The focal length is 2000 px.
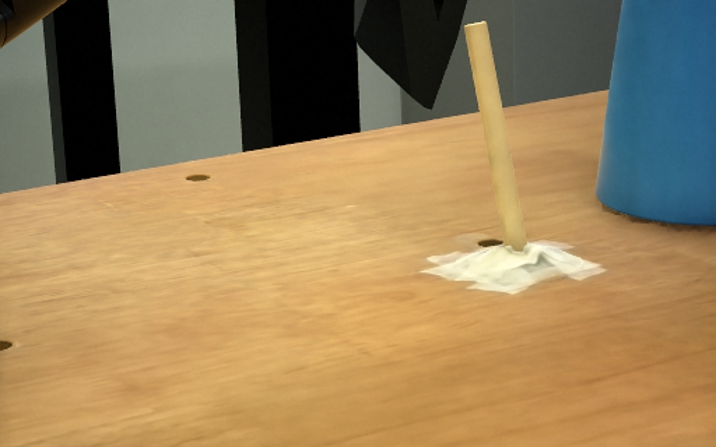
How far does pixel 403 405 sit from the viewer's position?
49.0 centimetres

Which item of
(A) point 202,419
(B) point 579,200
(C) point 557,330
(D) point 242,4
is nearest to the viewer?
(A) point 202,419

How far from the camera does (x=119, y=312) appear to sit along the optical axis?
567 millimetres

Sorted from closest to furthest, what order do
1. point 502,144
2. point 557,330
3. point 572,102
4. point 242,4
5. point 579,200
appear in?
point 557,330 → point 502,144 → point 579,200 → point 572,102 → point 242,4

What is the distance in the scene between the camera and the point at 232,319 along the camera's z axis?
0.56 meters

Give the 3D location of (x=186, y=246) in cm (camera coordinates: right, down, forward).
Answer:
(-5.4, 0.7, 62.5)

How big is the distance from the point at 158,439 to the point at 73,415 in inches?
1.12

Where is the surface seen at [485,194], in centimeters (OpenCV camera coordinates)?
(4.3, -1.0, 67.0)

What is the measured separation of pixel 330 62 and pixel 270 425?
2.024 feet

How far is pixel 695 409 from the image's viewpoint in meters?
0.48

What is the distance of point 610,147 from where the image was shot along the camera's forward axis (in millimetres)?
644

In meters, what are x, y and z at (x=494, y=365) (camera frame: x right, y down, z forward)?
(0.035, 0.037, 0.515)

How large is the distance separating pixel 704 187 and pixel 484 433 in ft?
0.59

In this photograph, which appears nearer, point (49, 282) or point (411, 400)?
point (411, 400)

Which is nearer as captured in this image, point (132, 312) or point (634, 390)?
point (634, 390)

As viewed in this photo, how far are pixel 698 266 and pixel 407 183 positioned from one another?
0.13 m

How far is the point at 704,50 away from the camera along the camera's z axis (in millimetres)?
614

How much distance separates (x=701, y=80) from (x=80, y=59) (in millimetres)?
1246

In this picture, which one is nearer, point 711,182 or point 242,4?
point 711,182

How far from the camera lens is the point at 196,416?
0.49 metres

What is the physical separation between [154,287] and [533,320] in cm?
11.5

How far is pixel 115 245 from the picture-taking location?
0.63 m

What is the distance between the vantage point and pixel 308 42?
1.08 meters
